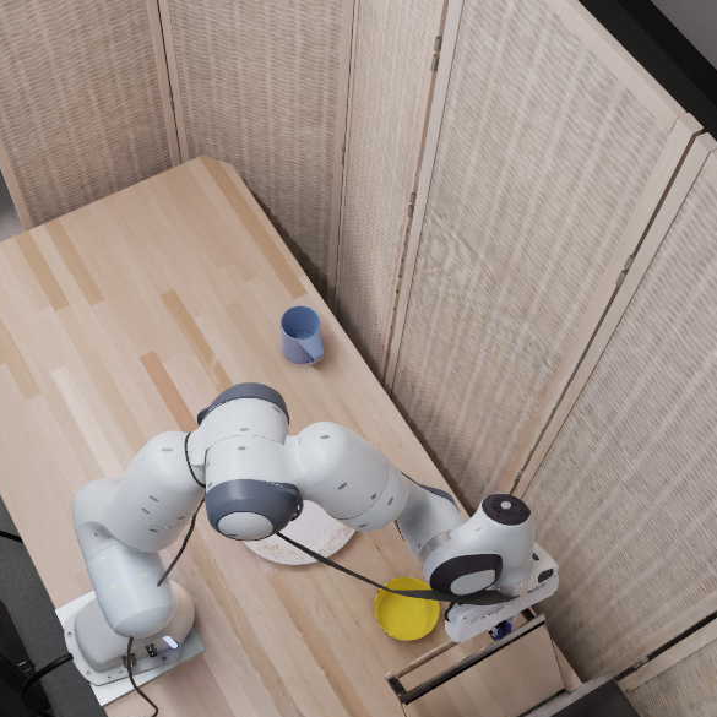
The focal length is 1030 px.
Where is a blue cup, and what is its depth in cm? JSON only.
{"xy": [302, 345], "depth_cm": 201.5}
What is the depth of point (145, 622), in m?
1.48
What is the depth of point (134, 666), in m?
1.82
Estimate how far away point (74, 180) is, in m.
2.23
